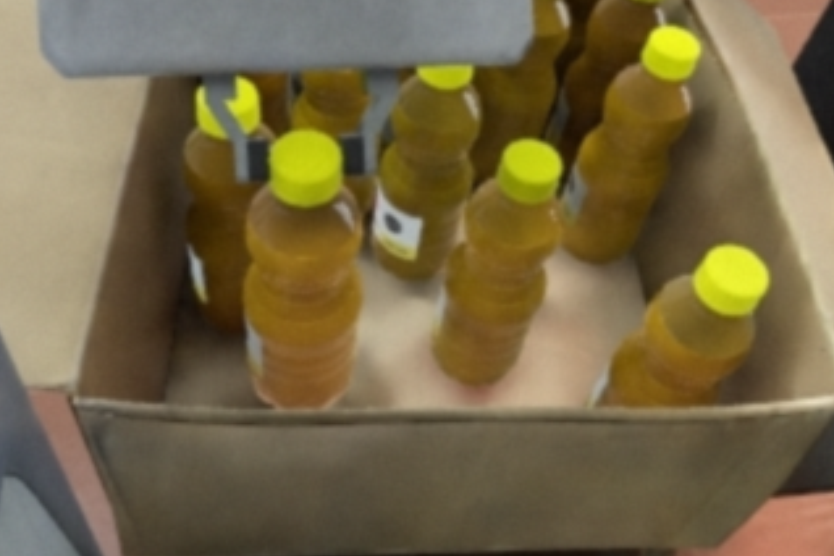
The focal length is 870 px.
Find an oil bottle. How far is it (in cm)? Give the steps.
Position in the image: (630, 177)
Edges: (581, 147), (663, 185)
Span in pixels = sqrt((663 - 581)**2 + (185 - 147)**2) = 90 px
True span ~ 6.1 cm
Distance from the camera = focal length * true span / span in pixels = 870 * 6.1 / 90 = 59.0 cm
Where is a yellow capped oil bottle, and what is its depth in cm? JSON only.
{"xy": [295, 268], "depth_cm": 39.5}
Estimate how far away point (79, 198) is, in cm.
39.6
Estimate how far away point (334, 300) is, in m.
0.43
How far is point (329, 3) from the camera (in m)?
0.35
